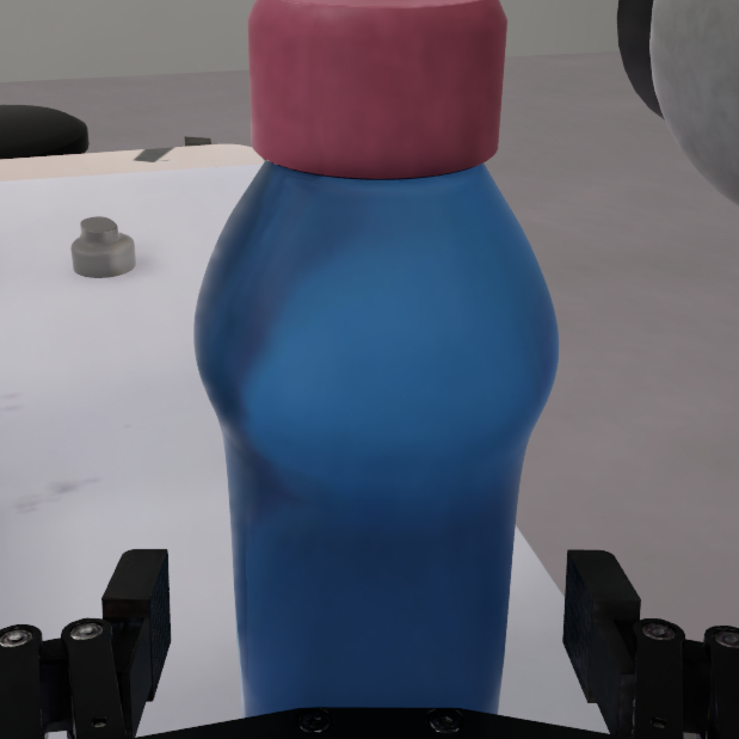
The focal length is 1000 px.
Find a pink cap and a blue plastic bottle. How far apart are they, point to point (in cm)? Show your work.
Pink cap: at (376, 106), depth ≈ 13.3 cm
Blue plastic bottle: at (417, 414), depth ≈ 12.2 cm
Offset across the image ≈ 4.0 cm
Depth offset = 13.3 − 12.2 = 1.1 cm
Distance = √(offset across the image² + depth offset²) = √(4.0² + 1.1²) = 4.1 cm
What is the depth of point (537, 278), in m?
0.14
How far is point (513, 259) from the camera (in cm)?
13.7
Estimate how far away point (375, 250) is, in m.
0.13
